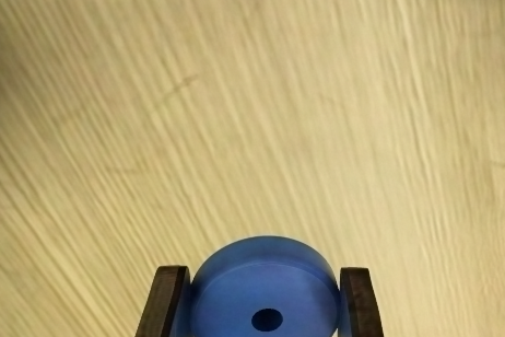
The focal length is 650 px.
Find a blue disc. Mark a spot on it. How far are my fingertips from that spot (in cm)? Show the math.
Where the fingertips would meet: pixel (265, 293), depth ~ 16.1 cm
Blue disc: pixel (241, 288), depth ~ 14.9 cm
Ahead = object depth - fingertip depth = 14.9 - 16.1 = -1.2 cm
Right of the fingertips ~ -0.5 cm
Down from the fingertips ~ -0.2 cm
Distance = sqrt(ahead**2 + right**2 + down**2) = sqrt((-1.2)**2 + (-0.5)**2 + (-0.2)**2) = 1.3 cm
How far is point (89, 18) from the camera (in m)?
0.219
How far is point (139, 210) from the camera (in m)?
0.263
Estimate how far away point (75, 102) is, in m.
0.235
